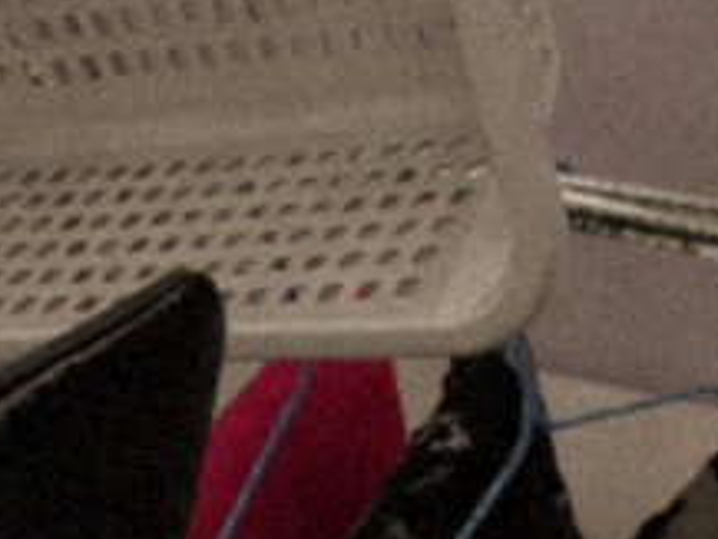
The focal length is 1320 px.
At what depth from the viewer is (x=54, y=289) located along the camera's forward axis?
0.411 meters

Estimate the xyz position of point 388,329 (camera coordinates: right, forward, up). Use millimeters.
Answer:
(8, 334, -15)

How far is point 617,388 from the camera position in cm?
104.5

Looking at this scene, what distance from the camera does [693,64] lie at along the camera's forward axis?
82.2 cm

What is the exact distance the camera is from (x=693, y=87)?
0.833 meters

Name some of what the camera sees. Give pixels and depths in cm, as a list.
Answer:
- white plastic basket (478, 286): 33.0 cm

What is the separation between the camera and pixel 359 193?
0.395 meters

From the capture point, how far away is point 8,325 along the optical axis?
0.402 meters

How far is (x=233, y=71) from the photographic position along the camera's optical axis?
0.448 metres

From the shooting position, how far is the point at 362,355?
0.343 meters

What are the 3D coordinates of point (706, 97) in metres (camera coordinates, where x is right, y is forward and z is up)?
(0.224, 0.831, 0.112)
